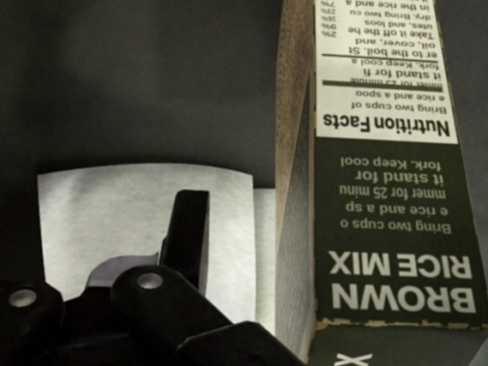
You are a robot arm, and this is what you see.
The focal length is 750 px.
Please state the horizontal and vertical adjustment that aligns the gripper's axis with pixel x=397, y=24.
Right 1.0 centimeters, up 4.0 centimeters.
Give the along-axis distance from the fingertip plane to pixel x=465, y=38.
14.9 centimeters.
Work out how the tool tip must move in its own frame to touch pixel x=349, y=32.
Left 0.2 centimeters, up 3.9 centimeters, forward 2.2 centimeters.
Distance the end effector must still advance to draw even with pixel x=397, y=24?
2.6 centimeters.
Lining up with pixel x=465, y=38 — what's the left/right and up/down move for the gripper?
Right 6.3 centimeters, up 1.0 centimeters.
